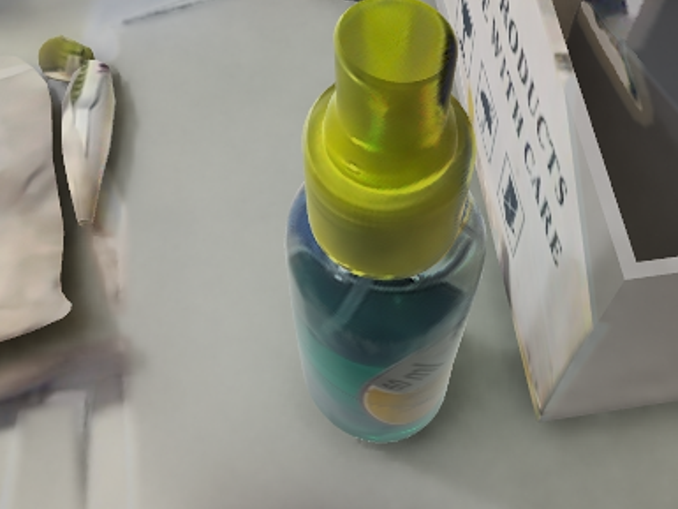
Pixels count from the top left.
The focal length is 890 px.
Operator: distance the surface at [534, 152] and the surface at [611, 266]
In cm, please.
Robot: 4.9 cm.
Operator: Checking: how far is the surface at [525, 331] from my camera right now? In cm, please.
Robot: 24.9 cm.
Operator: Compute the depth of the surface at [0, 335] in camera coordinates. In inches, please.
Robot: 9.7 in.
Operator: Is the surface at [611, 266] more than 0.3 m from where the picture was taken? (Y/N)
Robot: N.
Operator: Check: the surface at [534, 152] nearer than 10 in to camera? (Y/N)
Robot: Y.
